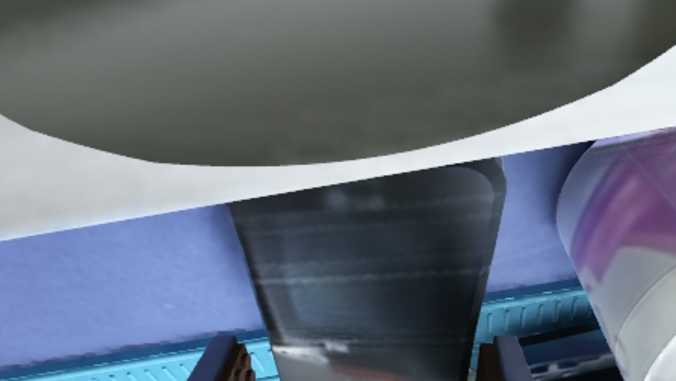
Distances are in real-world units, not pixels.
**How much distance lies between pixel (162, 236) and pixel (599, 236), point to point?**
5.2 in

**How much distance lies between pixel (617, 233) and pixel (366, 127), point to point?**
4.0 in

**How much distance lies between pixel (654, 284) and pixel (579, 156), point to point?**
2.0 in

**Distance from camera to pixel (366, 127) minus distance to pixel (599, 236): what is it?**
-3.2 in

